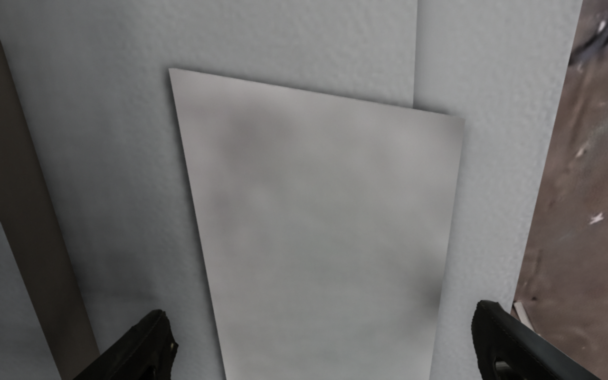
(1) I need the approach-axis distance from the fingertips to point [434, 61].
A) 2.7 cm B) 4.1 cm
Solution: A
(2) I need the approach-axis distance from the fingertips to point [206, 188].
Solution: 1.3 cm
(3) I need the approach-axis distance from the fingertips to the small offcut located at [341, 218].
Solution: 1.2 cm
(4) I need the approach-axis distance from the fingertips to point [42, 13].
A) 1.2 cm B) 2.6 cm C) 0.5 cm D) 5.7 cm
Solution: B
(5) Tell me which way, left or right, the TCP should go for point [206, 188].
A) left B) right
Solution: A
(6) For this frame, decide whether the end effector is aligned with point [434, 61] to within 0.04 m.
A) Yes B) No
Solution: B
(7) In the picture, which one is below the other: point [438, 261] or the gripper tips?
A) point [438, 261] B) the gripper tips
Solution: B
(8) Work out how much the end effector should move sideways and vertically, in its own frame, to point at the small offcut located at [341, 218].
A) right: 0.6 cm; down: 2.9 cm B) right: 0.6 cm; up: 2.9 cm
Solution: B
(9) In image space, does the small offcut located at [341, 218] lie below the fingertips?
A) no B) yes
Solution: A
